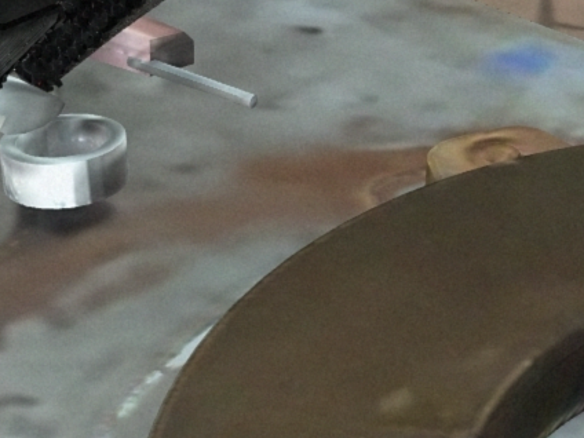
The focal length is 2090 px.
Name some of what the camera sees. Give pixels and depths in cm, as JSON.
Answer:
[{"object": "silver wrench", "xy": [53, 160], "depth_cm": 47.6}]

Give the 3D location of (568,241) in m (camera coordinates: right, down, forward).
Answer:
(0.068, 0.006, 0.516)

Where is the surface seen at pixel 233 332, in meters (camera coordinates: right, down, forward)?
(-0.013, 0.026, 0.481)

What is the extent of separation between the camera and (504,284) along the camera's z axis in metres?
0.500

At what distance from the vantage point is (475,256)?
0.510 meters

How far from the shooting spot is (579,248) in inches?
20.23

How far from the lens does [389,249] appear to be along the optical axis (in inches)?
20.13

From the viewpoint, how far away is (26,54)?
45.5 centimetres

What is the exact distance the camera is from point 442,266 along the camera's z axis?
50.6cm

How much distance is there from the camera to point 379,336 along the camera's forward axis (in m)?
0.481

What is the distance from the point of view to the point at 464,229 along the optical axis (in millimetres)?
520
